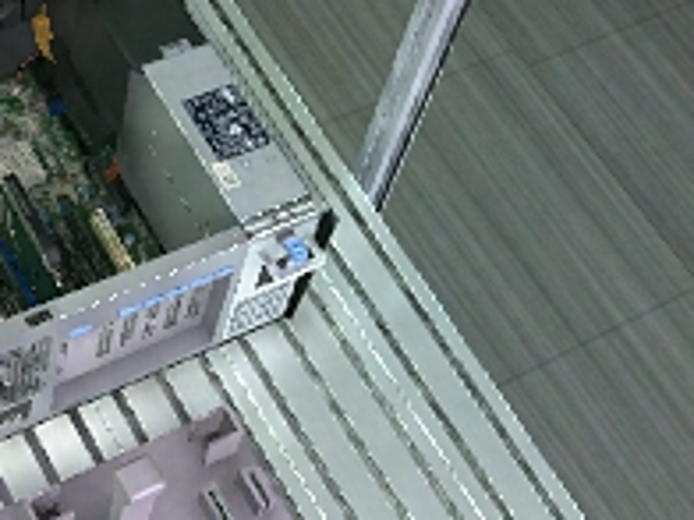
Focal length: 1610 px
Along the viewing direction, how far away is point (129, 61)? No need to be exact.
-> 4 ft
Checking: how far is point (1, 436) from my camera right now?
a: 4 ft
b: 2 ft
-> a
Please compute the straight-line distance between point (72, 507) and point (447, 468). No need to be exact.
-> 1 ft
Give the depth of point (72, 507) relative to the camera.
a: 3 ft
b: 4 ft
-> b
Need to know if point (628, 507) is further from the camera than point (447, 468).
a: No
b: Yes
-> b
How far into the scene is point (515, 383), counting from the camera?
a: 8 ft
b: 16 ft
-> a
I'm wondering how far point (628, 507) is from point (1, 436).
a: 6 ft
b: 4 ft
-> b
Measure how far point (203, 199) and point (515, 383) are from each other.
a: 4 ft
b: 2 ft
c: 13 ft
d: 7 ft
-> a
